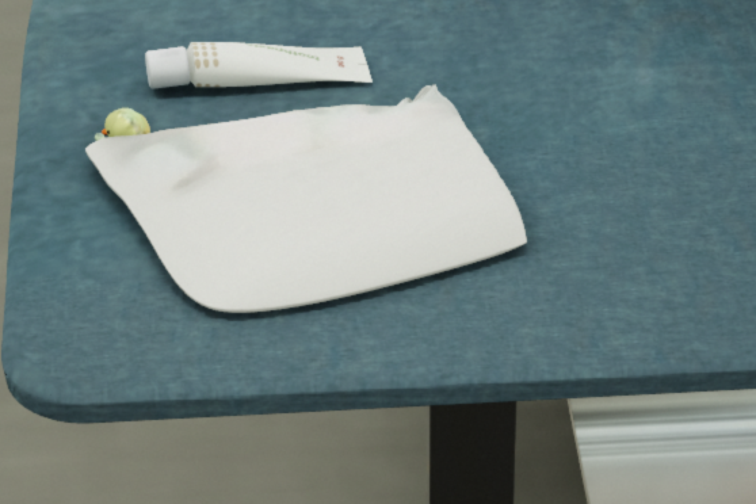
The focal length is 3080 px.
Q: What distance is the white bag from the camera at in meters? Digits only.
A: 2.38
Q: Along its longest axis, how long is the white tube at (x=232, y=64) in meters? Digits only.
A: 0.15
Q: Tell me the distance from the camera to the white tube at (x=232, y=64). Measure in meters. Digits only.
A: 2.54
